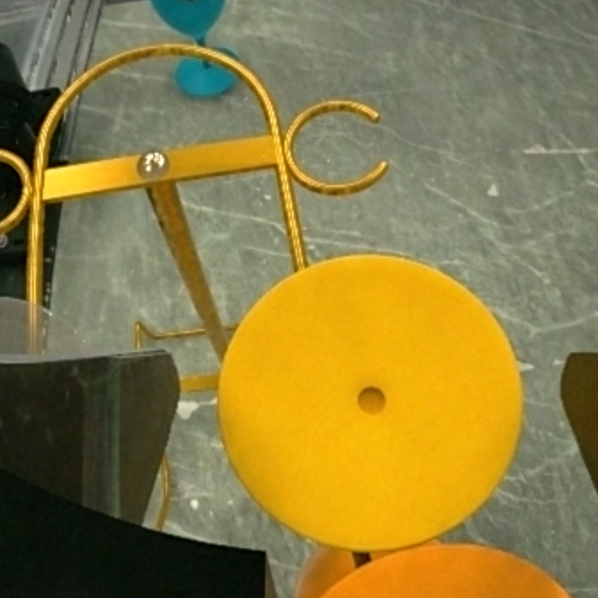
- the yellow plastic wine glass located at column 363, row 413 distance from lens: 142 mm
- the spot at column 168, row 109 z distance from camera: 585 mm
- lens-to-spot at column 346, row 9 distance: 635 mm
